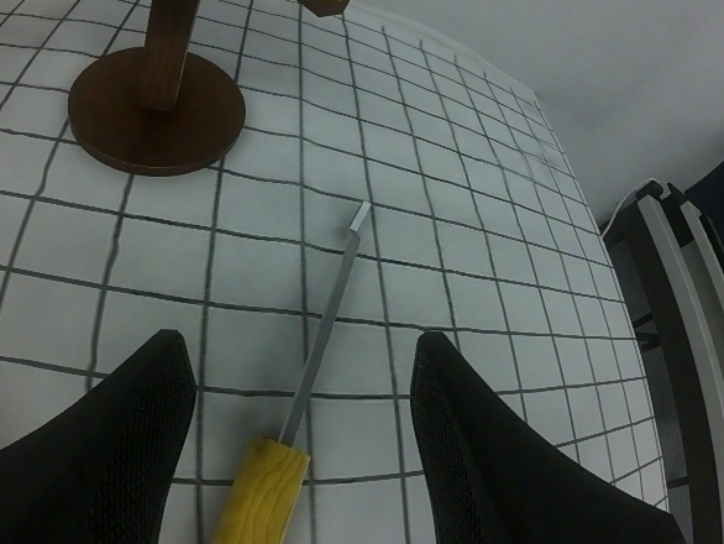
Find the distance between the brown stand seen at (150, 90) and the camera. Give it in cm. 19.4
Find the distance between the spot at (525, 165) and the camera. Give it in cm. 39.3
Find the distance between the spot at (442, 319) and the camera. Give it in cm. 24.5
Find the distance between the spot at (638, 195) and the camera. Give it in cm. 73.0
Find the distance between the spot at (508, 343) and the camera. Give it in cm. 26.2
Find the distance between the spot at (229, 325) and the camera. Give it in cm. 18.2
